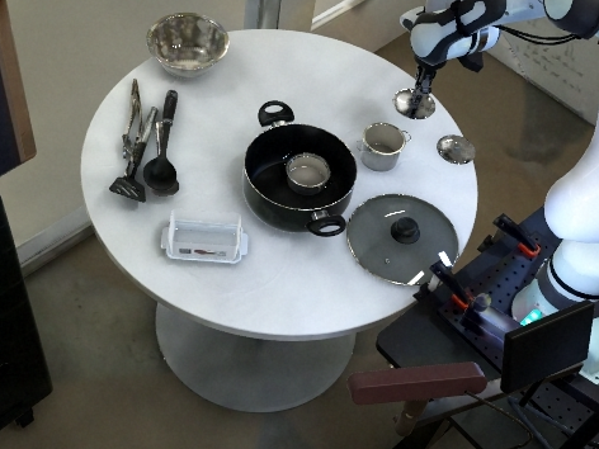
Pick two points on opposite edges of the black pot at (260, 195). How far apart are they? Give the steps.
True span ≈ 24.9 cm
Edge pixels: (243, 158), (355, 182)
Apparent span = √((355 - 243)² + (182 - 158)²) = 115 px
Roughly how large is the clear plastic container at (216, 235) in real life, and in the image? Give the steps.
True span ≈ 15.0 cm
Edge pixels: (169, 231), (239, 236)
Apparent span = √((239 - 169)² + (236 - 231)²) = 70 px
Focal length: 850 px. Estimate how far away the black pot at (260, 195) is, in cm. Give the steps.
Distance = focal length × true span / apparent span = 850 × 24.9 / 115 = 184.0 cm
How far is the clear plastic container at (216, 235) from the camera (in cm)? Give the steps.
Distance = focal length × true span / apparent span = 850 × 15.0 / 70 = 182.1 cm
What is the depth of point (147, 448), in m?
2.316
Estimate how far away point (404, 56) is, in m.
3.260
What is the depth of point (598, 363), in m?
1.511
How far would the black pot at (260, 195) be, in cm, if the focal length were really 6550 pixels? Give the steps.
Distance = focal length × true span / apparent span = 6550 × 24.9 / 115 = 1418.2 cm
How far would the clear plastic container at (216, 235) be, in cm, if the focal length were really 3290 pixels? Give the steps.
Distance = focal length × true span / apparent span = 3290 × 15.0 / 70 = 705.0 cm
